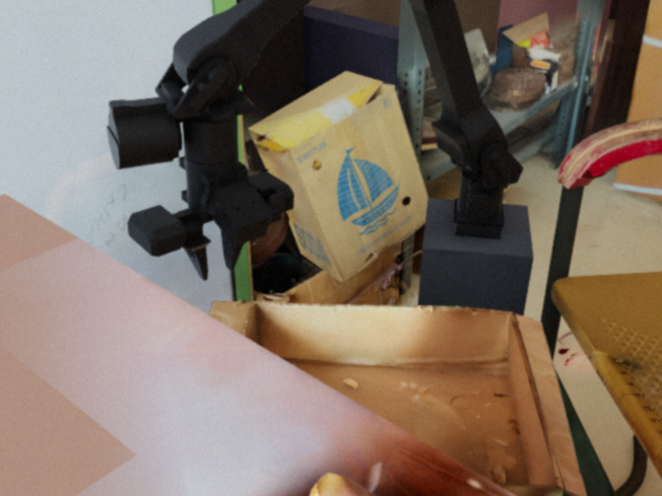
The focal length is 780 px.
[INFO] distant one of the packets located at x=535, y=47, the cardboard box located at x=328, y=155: packets
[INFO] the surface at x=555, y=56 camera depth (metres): 2.03
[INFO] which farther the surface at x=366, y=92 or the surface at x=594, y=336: surface at x=366, y=92
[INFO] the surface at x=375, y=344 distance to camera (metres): 0.78
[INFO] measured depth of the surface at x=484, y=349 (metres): 0.77
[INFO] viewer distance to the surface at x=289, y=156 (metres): 1.26
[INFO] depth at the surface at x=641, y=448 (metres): 1.30
